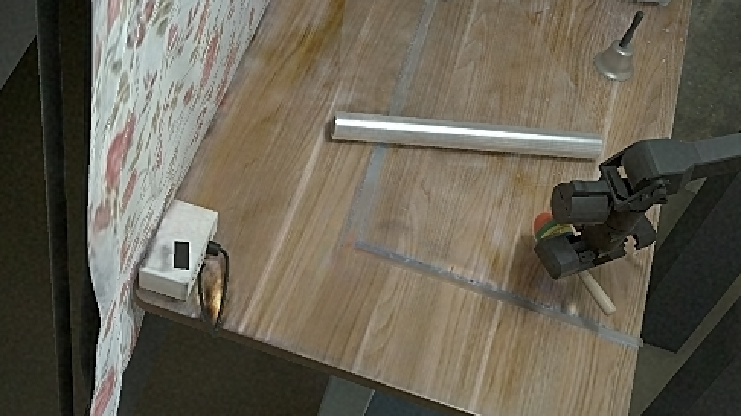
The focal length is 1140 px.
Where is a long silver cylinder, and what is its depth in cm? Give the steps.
Location: (342, 127)
Endpoints: (332, 124), (602, 147)
Apparent size = sqrt((602 - 332)^2 + (147 - 124)^2) = 271 px
Actual size: about 45.1 cm
Distance = focal length * actual size / apparent size = 1140 * 45.1 / 271 = 189.7 cm
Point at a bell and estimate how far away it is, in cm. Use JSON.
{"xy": [607, 64], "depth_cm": 202.8}
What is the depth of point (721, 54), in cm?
277.4
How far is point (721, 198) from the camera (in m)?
2.384
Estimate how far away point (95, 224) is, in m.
1.035
